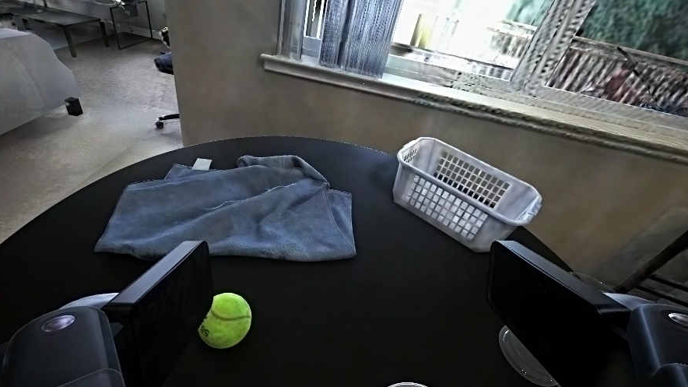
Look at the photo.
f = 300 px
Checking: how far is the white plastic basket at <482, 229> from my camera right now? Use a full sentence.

From where the picture was taken, the white plastic basket at <482, 229> is about 0.617 meters away.

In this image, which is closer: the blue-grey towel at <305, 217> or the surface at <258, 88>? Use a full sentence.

Between the blue-grey towel at <305, 217> and the surface at <258, 88>, the lens is nearest to the blue-grey towel at <305, 217>.

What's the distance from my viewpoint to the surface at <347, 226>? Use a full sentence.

Along the camera's viewing axis, the surface at <347, 226> is 0.614 meters out.

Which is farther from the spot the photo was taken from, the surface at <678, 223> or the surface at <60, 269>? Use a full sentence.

Measured from the camera, the farther of the surface at <678, 223> and the surface at <60, 269> is the surface at <678, 223>.

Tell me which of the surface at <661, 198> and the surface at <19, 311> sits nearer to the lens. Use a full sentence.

Comparing how far the surface at <661, 198> and the surface at <19, 311> are from the camera, the nearer is the surface at <19, 311>.

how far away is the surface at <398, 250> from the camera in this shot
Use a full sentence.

From the lens, the surface at <398, 250> is about 0.602 meters away.

